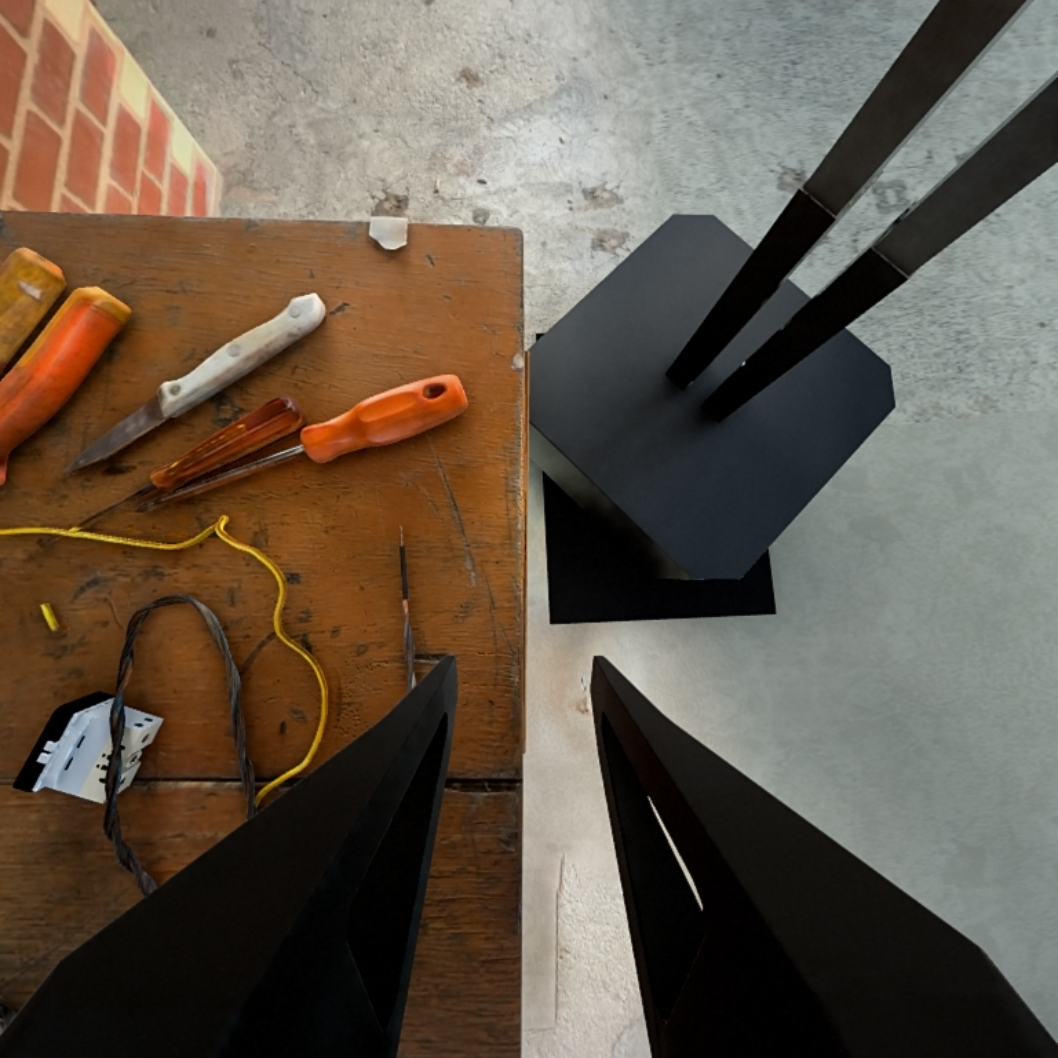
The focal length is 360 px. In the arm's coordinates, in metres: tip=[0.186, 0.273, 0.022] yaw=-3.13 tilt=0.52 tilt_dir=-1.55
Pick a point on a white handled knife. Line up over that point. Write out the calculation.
White handled knife: at (201, 385)
Where the gripper would land: (523, 620)
Error right in the picture ≈ -0.190 m
Error up in the picture ≈ 0.137 m
Picture right, in the arm's axes = (cos(yaw), sin(yaw)) = (cos(-3.13), sin(-3.13)) = (-1.000, -0.012)
Picture up, in the arm's axes = (-sin(yaw), cos(yaw)) = (0.012, -1.000)
Move = error right * picture right + error up * picture up = -0.190 * (-1.000, -0.012) + 0.137 * (0.012, -1.000) = (0.192, -0.135) m
Target = tip + move = (0.186, 0.273) + (0.192, -0.135) = (0.378, 0.138) m
Distance to move = sqrt(0.192^2 + (-0.135)^2) = 0.235 m
Lined up to begin with (within 0.02 m)? 0.235 >= 0.02, so no
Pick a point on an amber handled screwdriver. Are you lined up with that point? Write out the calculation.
Amber handled screwdriver: at (210, 452)
Where the gripper would land: (523, 620)
Error right in the picture ≈ -0.176 m
Error up in the picture ≈ 0.094 m
Picture right, in the arm's axes = (cos(yaw), sin(yaw)) = (cos(-3.13), sin(-3.13)) = (-1.000, -0.012)
Picture up, in the arm's axes = (-sin(yaw), cos(yaw)) = (0.012, -1.000)
Move = error right * picture right + error up * picture up = -0.176 * (-1.000, -0.012) + 0.094 * (0.012, -1.000) = (0.177, -0.092) m
Target = tip + move = (0.186, 0.273) + (0.177, -0.092) = (0.363, 0.181) m
Distance to move = sqrt(0.177^2 + (-0.092)^2) = 0.199 m
Lined up (within 0.02 m)? 0.199 >= 0.02, so no
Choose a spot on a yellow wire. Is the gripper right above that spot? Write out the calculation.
Yellow wire: at (258, 798)
Where the gripper would land: (523, 620)
Error right in the picture ≈ -0.140 m
Error up in the picture ≈ -0.091 m
Picture right, in the arm's axes = (cos(yaw), sin(yaw)) = (cos(-3.13), sin(-3.13)) = (-1.000, -0.012)
Picture up, in the arm's axes = (-sin(yaw), cos(yaw)) = (0.012, -1.000)
Move = error right * picture right + error up * picture up = -0.140 * (-1.000, -0.012) + (-0.091) * (0.012, -1.000) = (0.139, 0.093) m
Target = tip + move = (0.186, 0.273) + (0.139, 0.093) = (0.325, 0.366) m
Distance to move = sqrt(0.139^2 + 0.093^2) = 0.167 m
Lined up (within 0.02 m)? 0.167 >= 0.02, so no
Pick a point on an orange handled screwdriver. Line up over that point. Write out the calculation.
Orange handled screwdriver: at (336, 434)
Where the gripper would land: (523, 620)
Error right in the picture ≈ -0.104 m
Error up in the picture ≈ 0.104 m
Picture right, in the arm's axes = (cos(yaw), sin(yaw)) = (cos(-3.13), sin(-3.13)) = (-1.000, -0.012)
Picture up, in the arm's axes = (-sin(yaw), cos(yaw)) = (0.012, -1.000)
Move = error right * picture right + error up * picture up = -0.104 * (-1.000, -0.012) + 0.104 * (0.012, -1.000) = (0.105, -0.103) m
Target = tip + move = (0.186, 0.273) + (0.105, -0.103) = (0.291, 0.170) m
Distance to move = sqrt(0.105^2 + (-0.103)^2) = 0.147 m
Lined up to begin with (within 0.02 m)? 0.147 >= 0.02, so no
